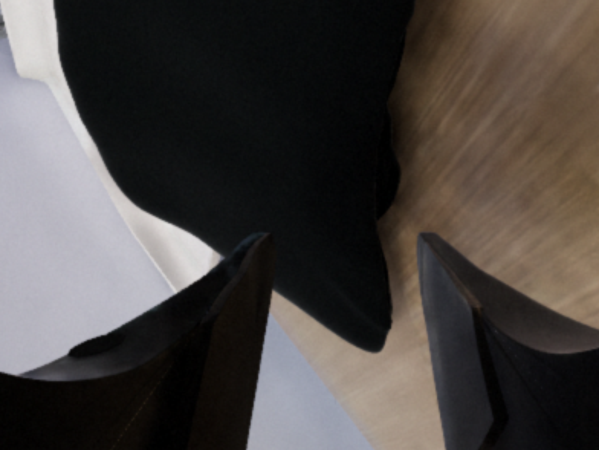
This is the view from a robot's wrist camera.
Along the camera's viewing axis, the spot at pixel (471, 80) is 0.135 m out.
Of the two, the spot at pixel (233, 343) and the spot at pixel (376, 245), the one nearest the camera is the spot at pixel (233, 343).
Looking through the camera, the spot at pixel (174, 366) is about 0.085 m away.
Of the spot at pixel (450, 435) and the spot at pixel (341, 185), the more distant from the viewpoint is the spot at pixel (341, 185).
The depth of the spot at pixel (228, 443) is 0.110 m.
